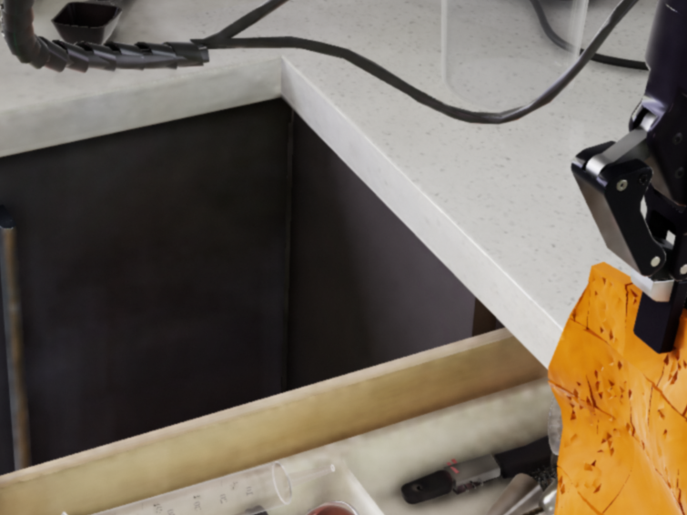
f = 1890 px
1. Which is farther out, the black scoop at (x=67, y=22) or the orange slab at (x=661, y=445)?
The black scoop
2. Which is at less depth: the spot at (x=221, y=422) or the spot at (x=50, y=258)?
The spot at (x=221, y=422)
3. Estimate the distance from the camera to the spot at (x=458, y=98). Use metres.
1.40 m
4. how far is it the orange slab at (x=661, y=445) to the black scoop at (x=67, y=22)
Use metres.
0.74 m
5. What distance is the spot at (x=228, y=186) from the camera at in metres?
1.51 m
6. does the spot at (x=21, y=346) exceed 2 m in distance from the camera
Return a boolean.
False
